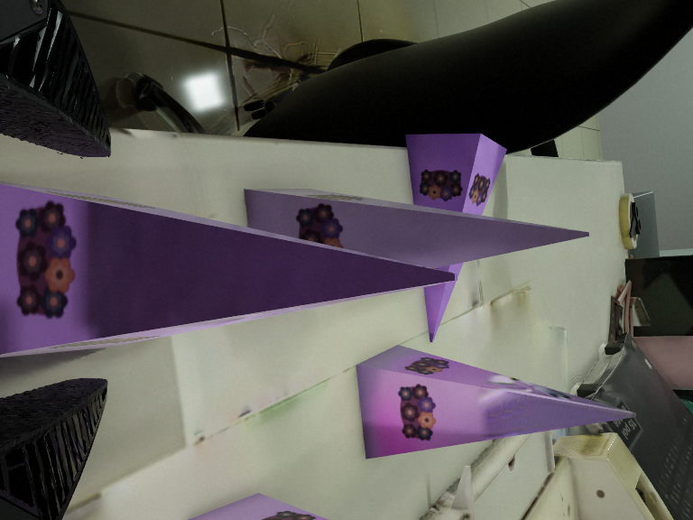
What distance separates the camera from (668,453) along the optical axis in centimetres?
85.0

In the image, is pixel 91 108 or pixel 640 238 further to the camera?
pixel 640 238

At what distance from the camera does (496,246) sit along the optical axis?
0.280 meters

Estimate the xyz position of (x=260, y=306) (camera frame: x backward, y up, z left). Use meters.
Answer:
(-0.159, -0.012, 0.021)

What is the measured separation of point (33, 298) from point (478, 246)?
17.8cm

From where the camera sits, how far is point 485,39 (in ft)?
2.684

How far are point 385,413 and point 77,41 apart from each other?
0.285 meters

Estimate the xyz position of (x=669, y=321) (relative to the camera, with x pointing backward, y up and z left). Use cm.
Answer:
(-122.7, -11.9, -61.9)

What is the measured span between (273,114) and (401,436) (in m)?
0.634

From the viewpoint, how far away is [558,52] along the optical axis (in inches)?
27.09

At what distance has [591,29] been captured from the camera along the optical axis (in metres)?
0.682

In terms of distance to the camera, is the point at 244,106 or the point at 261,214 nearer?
the point at 261,214

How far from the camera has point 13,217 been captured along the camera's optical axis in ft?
0.621

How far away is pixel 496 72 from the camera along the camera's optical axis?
0.725 metres

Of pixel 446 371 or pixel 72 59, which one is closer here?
pixel 72 59

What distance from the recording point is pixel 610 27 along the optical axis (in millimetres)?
651

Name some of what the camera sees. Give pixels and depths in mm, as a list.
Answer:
- paper pyramid (405, 391): 379 mm

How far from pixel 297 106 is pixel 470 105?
290 mm
